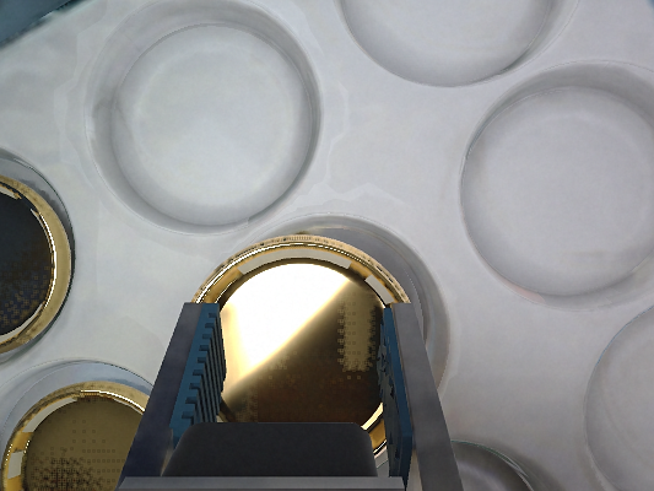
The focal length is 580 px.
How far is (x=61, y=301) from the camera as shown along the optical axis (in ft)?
0.686

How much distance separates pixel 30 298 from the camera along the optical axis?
0.212 m

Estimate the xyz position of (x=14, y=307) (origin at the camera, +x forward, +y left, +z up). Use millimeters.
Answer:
(213, 116, -23)

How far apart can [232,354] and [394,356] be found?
5.1 cm

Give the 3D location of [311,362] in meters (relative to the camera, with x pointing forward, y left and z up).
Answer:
(0.162, 0.004, -0.033)

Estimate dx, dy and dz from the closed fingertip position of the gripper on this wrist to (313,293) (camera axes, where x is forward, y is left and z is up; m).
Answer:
(0.007, -0.004, 0.011)

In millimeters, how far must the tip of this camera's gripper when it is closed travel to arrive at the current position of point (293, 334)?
7

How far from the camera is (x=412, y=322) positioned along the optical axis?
0.468 ft

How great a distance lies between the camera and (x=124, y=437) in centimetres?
21.2

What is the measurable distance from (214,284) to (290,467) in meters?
0.096

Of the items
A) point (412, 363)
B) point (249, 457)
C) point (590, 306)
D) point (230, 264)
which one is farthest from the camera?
point (590, 306)

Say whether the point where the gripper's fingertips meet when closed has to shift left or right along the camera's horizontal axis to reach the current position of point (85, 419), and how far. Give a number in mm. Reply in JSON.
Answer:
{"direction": "left", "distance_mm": 82}

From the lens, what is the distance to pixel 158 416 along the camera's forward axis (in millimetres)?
117

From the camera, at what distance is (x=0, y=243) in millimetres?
213

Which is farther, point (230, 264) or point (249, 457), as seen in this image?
point (230, 264)

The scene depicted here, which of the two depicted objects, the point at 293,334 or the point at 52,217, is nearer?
the point at 293,334

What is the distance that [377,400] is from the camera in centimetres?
16.2

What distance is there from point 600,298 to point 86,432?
0.629 ft

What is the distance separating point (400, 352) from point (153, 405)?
0.182ft

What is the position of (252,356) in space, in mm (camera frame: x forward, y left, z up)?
(162, 21, -31)

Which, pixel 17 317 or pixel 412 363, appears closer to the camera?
pixel 412 363

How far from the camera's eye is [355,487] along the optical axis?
0.179 feet

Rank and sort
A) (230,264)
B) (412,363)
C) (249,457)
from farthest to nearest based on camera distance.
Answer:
(230,264)
(412,363)
(249,457)

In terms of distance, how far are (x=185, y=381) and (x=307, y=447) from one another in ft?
0.218

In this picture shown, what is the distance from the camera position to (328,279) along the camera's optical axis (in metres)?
0.162

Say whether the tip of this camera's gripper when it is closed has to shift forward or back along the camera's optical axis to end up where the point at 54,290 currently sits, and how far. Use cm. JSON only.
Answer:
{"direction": "forward", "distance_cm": 4.9}

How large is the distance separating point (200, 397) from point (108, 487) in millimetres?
115
